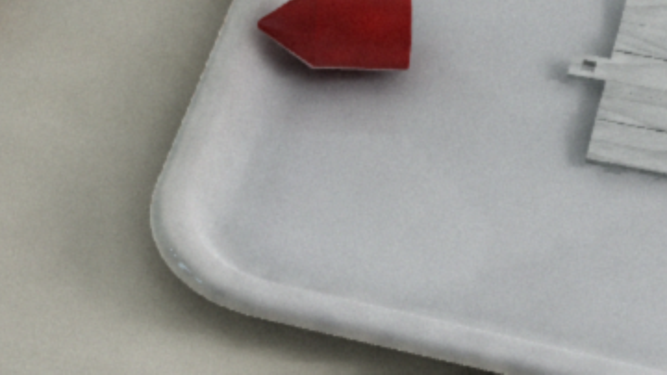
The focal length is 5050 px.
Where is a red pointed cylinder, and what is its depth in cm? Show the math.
Pixel: (380, 26)
Edges: (257, 24), (411, 28)
Apparent size = sqrt((411 - 257)^2 + (28 - 24)^2) = 154 px
True size ≈ 3.6 cm
Depth = focal length * true size / apparent size = 5050 * 3.6 / 154 = 118.1 cm
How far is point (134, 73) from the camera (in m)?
1.17
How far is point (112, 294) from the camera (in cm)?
111.8
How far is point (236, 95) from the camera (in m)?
1.15
